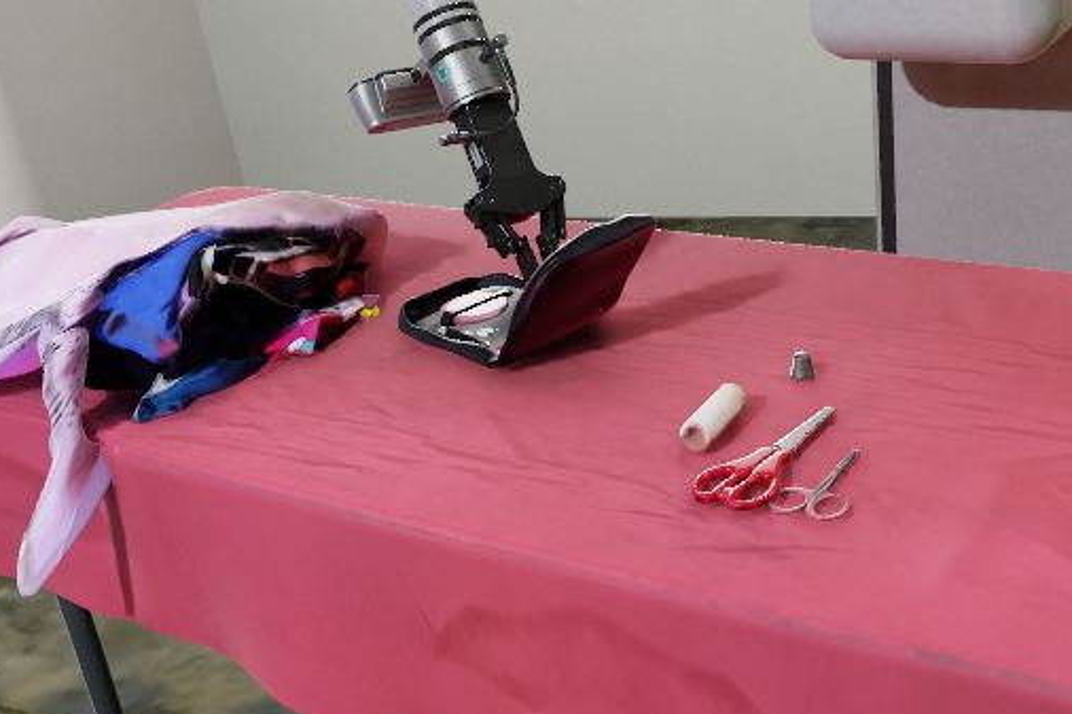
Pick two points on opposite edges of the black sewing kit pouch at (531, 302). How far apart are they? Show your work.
True span ~ 18.7 cm
Edge pixels: (426, 345), (637, 261)
Apparent span = sqrt((637 - 426)**2 + (345 - 261)**2) = 227 px
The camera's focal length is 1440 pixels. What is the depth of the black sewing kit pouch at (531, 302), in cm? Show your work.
Distance = focal length * true span / apparent span = 1440 * 18.7 / 227 = 118.6 cm
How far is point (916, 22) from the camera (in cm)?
113.2
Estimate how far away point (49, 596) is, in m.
2.492
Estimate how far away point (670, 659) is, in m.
0.842
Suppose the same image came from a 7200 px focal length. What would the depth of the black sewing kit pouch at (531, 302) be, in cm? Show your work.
Distance = focal length * true span / apparent span = 7200 * 18.7 / 227 = 593.1 cm
